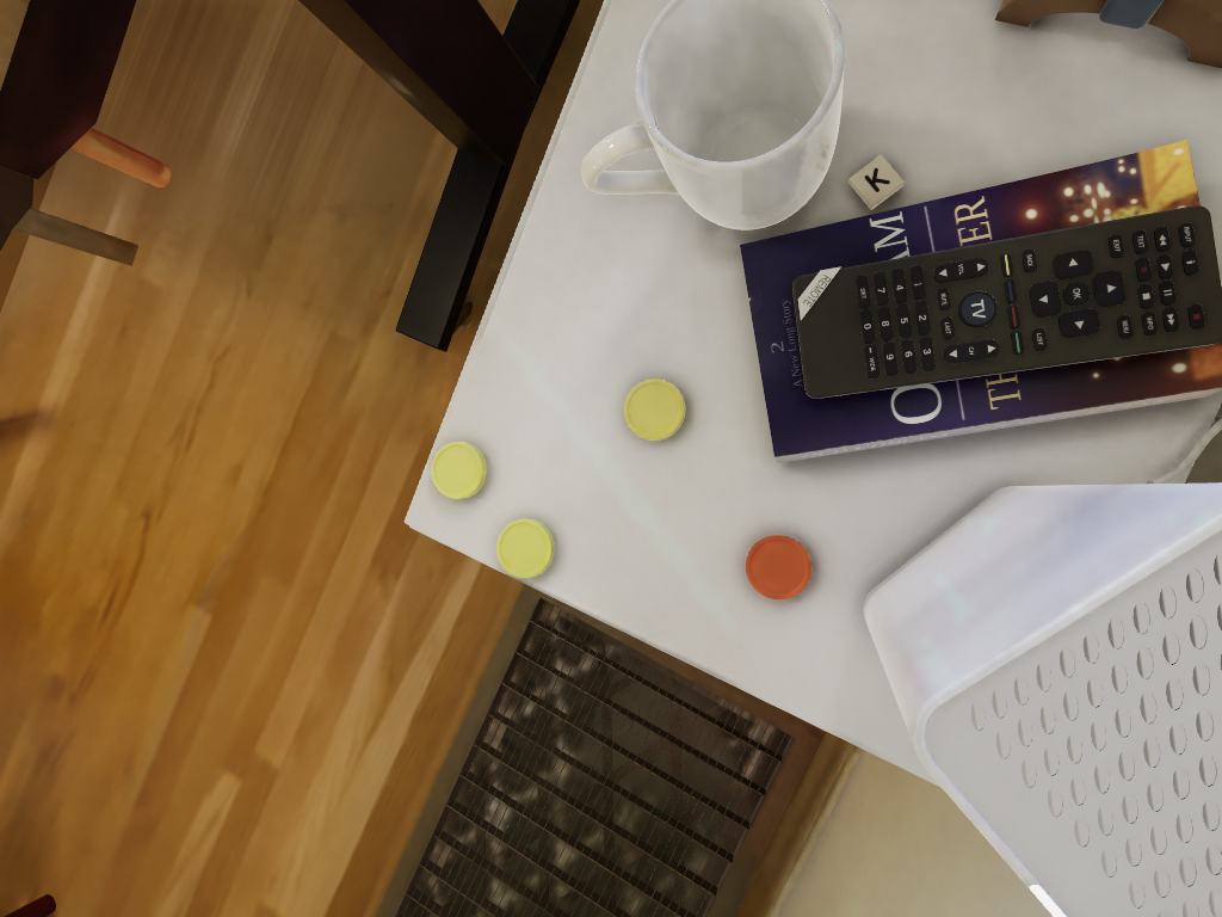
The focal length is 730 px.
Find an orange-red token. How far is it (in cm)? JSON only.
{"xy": [784, 577], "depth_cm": 36.7}
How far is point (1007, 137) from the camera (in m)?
0.352
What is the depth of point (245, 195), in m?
1.224
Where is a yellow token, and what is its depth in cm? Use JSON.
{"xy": [650, 411], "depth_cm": 38.7}
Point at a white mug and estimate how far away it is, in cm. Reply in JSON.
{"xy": [735, 115], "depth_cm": 37.7}
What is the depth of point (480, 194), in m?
0.977
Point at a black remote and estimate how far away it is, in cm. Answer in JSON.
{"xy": [1040, 296], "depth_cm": 29.6}
